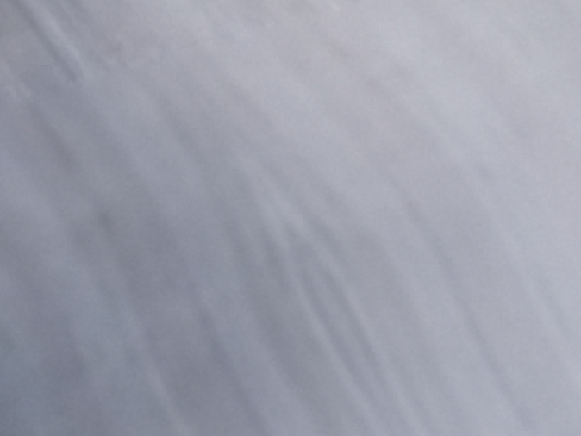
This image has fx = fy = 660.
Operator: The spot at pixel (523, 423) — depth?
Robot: 22.2 cm
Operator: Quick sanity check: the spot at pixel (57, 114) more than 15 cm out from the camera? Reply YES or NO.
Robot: YES
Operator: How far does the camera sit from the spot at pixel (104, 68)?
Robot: 22.9 cm
